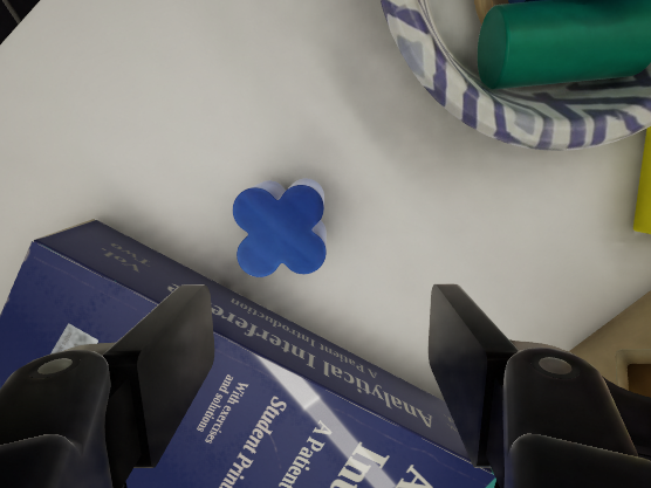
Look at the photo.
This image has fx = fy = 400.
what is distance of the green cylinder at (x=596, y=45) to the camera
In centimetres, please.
14.5 centimetres.
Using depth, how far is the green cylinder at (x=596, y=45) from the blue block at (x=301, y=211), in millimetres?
126 millimetres.
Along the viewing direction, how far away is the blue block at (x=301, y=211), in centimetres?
15.6 centimetres.
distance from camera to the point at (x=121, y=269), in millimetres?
169 millimetres.
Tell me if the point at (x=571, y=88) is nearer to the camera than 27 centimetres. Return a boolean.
True
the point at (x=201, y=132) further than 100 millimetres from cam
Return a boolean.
True
